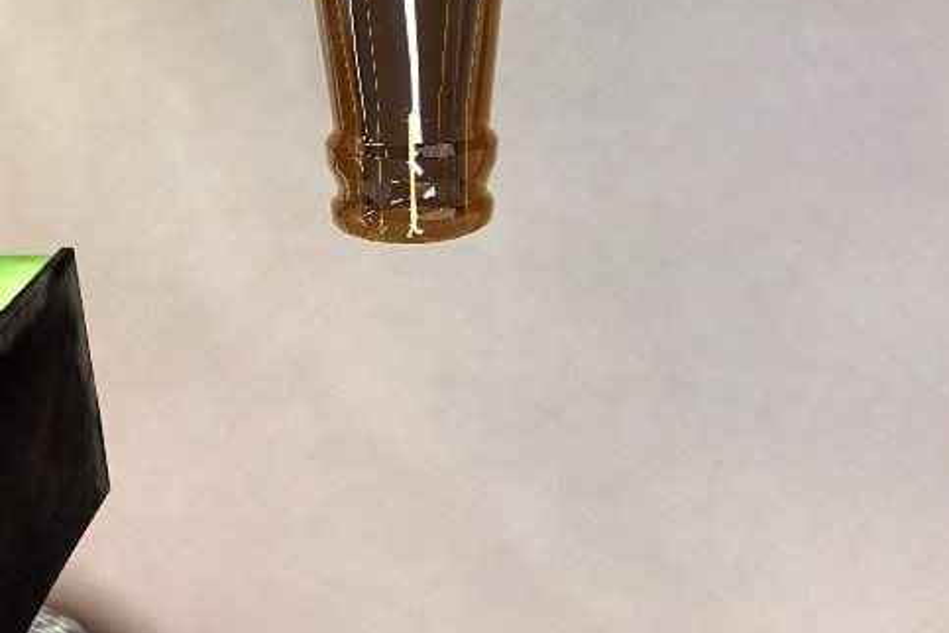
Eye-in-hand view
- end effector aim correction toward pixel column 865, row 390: right: 0.05 m / down: 0.08 m
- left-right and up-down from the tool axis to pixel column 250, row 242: left: 0.06 m / down: 0.05 m
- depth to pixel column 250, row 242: 0.23 m
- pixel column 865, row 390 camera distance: 0.24 m
